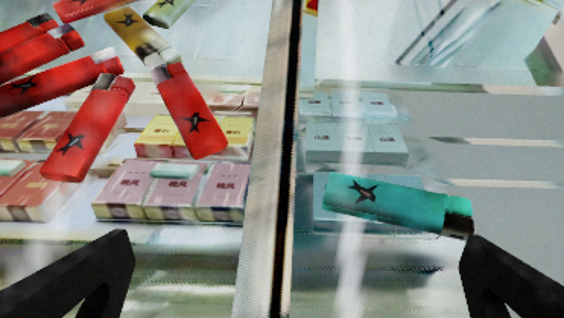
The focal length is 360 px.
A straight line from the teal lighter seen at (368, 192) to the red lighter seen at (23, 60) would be 25.0 cm long.
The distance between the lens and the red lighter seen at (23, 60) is 26.8 cm.
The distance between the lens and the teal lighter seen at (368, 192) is 19.6 cm.
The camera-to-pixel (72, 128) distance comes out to 23.0 cm.
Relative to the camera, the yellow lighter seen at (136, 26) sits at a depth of 28.6 cm.
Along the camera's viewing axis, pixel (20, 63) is 26.7 cm out.
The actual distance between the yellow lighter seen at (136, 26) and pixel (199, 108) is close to 10.2 cm.
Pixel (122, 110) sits 24.7 cm from the camera.
